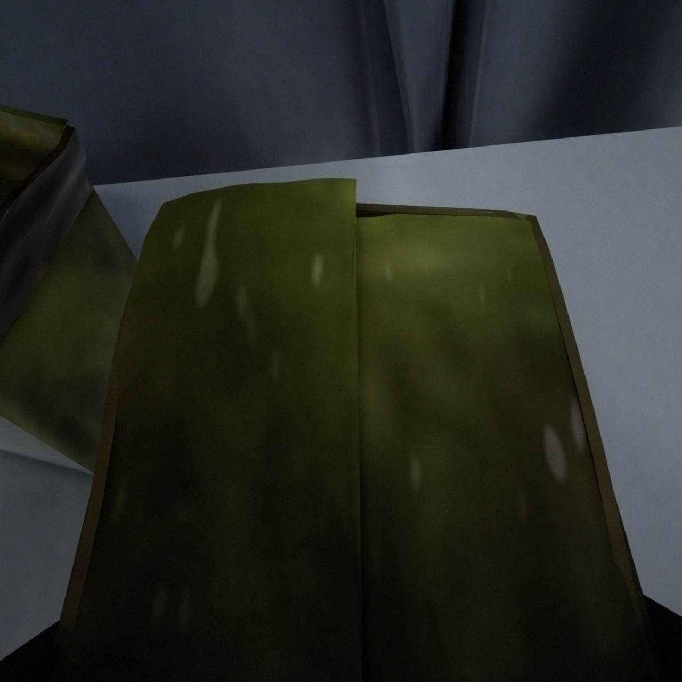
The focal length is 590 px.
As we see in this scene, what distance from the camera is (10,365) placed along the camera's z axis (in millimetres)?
183

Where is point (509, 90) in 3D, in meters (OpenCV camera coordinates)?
(0.089, -0.133, 0.312)

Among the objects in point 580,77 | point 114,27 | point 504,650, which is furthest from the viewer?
point 580,77

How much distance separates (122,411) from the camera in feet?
0.357

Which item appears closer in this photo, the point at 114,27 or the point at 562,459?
the point at 562,459

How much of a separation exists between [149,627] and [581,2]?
304 millimetres

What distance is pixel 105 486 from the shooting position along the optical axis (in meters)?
0.102

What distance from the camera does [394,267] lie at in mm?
127

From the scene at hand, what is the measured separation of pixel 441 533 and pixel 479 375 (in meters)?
0.031

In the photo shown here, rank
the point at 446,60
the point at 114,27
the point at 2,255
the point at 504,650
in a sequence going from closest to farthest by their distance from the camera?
the point at 504,650
the point at 2,255
the point at 114,27
the point at 446,60

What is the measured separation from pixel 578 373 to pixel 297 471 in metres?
0.057

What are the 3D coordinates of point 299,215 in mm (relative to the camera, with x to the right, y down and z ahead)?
(-9, -27, 128)

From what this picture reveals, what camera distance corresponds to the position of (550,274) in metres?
0.126

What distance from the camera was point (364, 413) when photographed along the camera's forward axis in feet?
0.352

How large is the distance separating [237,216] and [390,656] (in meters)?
0.091

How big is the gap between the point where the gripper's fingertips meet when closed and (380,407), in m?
0.039

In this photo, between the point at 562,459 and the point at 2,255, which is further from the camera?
the point at 2,255

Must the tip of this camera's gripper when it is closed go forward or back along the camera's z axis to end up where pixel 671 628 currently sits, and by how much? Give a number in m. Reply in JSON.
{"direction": "back", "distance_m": 0.017}

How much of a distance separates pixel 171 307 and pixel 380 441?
0.163 feet

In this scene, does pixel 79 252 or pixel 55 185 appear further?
pixel 79 252

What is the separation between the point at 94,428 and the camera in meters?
0.236

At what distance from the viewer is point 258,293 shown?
118 mm

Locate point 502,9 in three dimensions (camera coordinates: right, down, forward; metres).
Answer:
(0.077, -0.158, 0.280)

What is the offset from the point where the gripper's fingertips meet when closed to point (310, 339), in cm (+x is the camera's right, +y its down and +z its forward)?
(-0.8, -5.1, 0.8)

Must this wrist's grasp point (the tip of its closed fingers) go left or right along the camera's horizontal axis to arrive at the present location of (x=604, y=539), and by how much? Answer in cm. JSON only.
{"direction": "right", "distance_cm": 4.1}

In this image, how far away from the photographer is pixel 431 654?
8.7 cm
